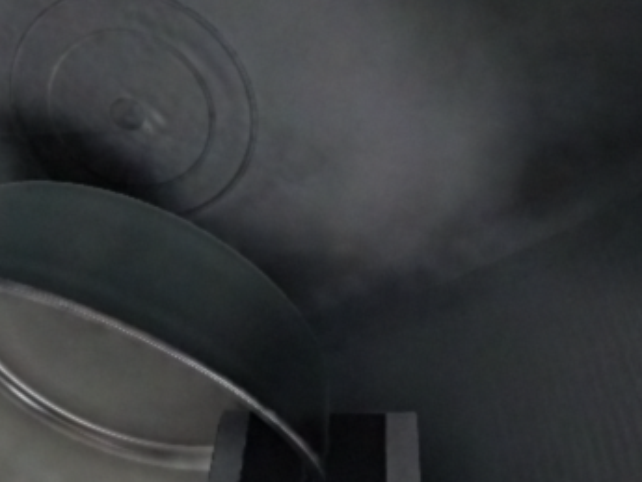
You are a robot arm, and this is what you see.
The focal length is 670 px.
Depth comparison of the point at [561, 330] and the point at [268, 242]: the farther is the point at [268, 242].
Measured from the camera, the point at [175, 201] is 15 cm away.
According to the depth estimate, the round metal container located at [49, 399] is 15 cm from the camera.
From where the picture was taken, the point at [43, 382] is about 15 cm away.
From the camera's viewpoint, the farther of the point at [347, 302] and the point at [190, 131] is the point at [347, 302].
